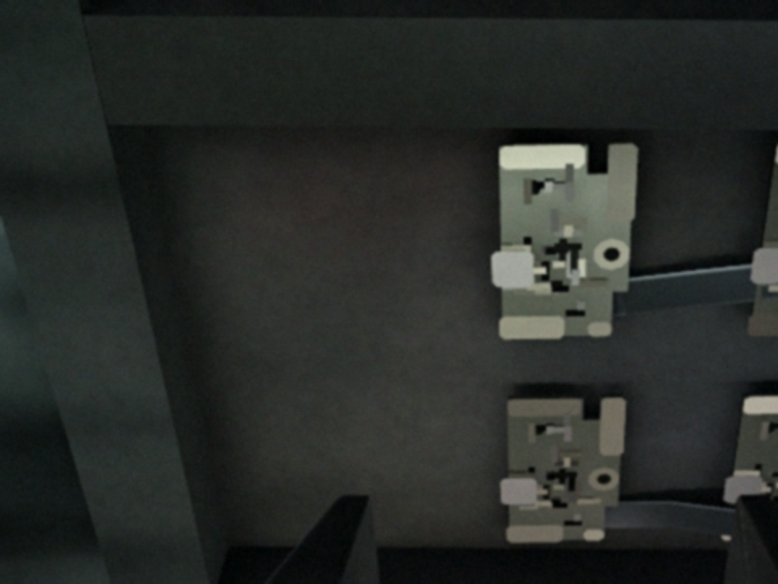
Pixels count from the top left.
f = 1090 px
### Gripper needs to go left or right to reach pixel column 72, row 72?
left

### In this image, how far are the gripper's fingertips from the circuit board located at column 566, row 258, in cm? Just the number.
7.5

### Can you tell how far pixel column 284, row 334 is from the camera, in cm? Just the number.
19.1

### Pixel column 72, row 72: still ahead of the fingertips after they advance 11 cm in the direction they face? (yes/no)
No.

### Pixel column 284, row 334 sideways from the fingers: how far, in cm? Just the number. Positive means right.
-4.4

